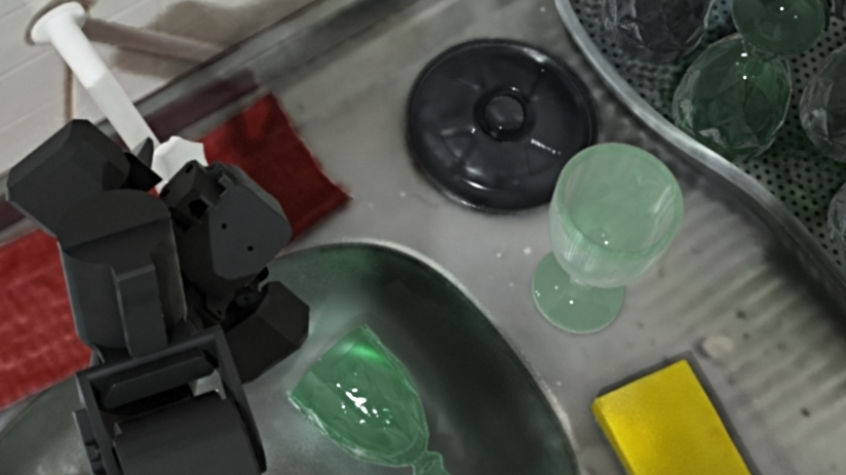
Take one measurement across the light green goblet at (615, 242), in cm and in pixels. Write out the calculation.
True size ≈ 7.6 cm
Opposite edges: (548, 222), (661, 257)
Apparent size = √((661 − 548)² + (257 − 222)²) = 118 px
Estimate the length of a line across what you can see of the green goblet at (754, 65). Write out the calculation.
True size ≈ 6.2 cm
Opposite edges: (715, 42), (791, 87)
Apparent size = √((791 − 715)² + (87 − 42)²) = 88 px
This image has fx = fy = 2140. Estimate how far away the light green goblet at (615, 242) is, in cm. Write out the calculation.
Distance = focal length × true size / apparent size = 2140 × 7.6 / 118 = 137.8 cm
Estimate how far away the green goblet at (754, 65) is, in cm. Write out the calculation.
Distance = focal length × true size / apparent size = 2140 × 6.2 / 88 = 150.8 cm
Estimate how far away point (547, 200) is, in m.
1.553
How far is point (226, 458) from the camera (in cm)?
102.7
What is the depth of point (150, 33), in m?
1.438
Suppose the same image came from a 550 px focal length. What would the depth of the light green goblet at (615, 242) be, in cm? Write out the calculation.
Distance = focal length × true size / apparent size = 550 × 7.6 / 118 = 35.4 cm
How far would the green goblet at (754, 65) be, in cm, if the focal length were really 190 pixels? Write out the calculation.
Distance = focal length × true size / apparent size = 190 × 6.2 / 88 = 13.4 cm
